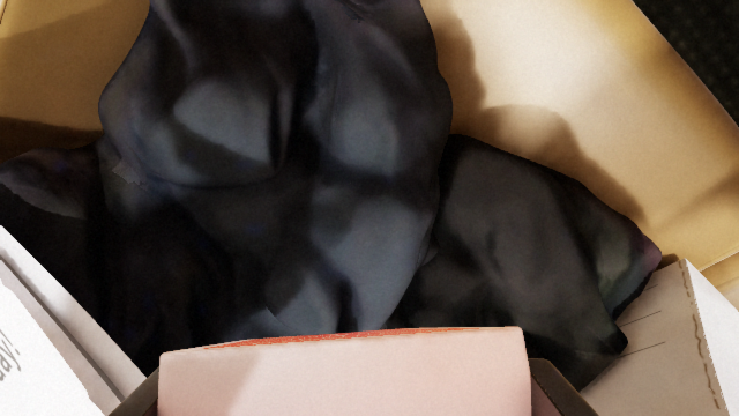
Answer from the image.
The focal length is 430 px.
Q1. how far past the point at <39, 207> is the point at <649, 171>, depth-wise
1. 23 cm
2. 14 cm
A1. 2

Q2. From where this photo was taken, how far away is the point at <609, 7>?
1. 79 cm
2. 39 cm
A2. 2

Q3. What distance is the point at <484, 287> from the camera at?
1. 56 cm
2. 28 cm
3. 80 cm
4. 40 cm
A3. 4

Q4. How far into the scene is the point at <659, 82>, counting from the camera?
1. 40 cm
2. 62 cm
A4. 1

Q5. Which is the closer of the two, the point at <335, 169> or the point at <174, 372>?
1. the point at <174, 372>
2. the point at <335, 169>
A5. 1

